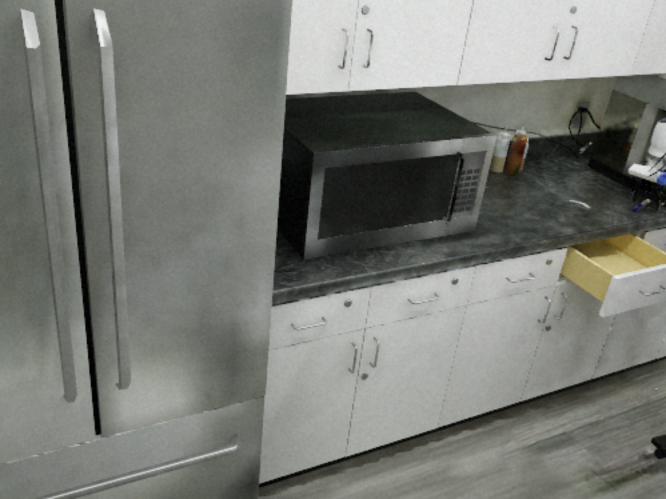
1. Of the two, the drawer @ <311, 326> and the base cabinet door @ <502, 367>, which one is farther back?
The base cabinet door.
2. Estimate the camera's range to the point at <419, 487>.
About 2.50 meters.
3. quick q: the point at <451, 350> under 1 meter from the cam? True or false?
False.
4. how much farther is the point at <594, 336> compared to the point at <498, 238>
About 0.48 meters.
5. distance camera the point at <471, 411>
About 2.67 meters.
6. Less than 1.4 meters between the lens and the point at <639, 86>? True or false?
False.
